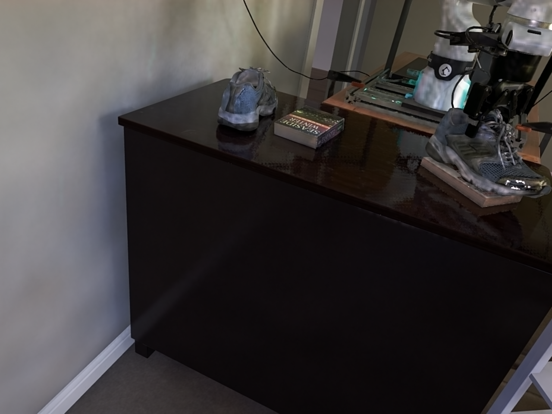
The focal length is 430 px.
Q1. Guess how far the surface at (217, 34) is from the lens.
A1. 1.288 meters

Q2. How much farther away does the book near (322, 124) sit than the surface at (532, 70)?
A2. 0.223 meters

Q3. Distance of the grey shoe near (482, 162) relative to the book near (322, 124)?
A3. 0.347 meters

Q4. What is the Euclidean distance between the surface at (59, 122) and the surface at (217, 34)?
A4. 0.617 meters

